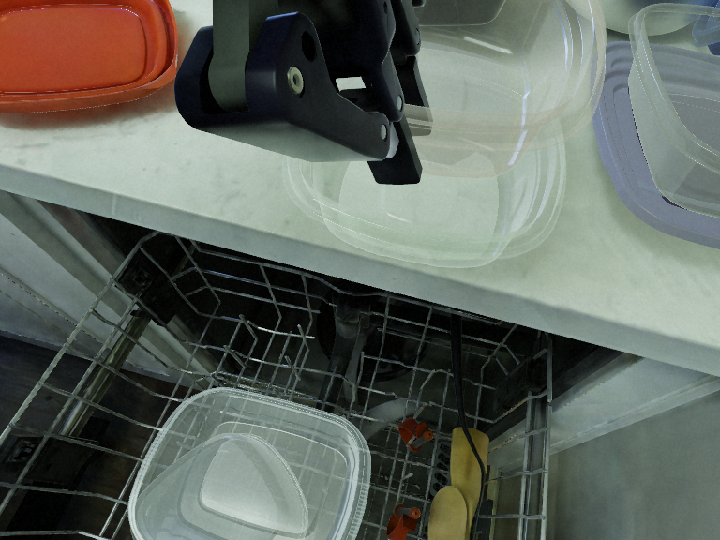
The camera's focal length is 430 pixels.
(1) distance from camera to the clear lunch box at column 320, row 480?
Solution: Approximately 467 mm.
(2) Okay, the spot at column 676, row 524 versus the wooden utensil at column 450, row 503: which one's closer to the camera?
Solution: The spot at column 676, row 524.
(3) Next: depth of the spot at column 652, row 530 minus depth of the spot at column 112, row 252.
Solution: Approximately -187 mm.
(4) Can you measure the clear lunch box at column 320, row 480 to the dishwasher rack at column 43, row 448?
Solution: Approximately 290 mm.
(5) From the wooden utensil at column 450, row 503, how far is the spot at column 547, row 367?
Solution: Approximately 216 mm.
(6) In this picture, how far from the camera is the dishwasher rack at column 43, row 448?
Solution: Approximately 481 mm.
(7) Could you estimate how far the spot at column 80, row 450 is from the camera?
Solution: Approximately 536 mm.
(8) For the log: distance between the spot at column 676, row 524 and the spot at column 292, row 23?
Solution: Approximately 508 mm.
